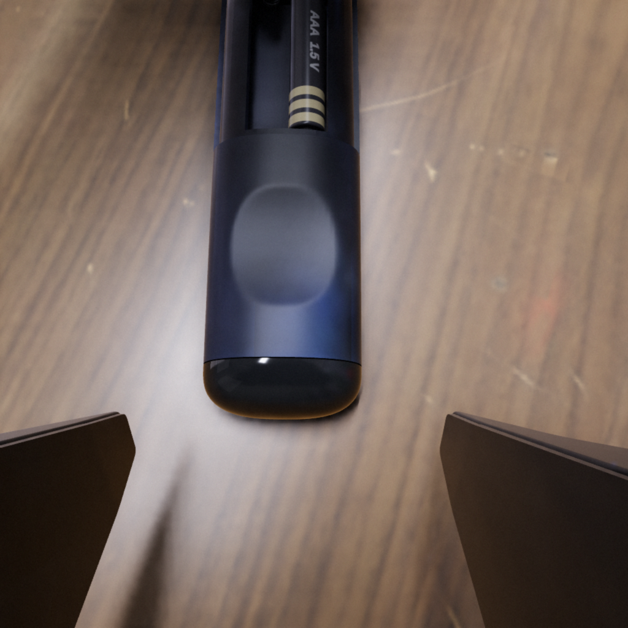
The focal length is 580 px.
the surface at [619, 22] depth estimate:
0.191 m
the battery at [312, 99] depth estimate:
0.159 m
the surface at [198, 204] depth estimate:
0.172 m
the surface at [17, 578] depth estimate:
0.075 m
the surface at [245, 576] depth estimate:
0.149 m
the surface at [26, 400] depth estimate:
0.157 m
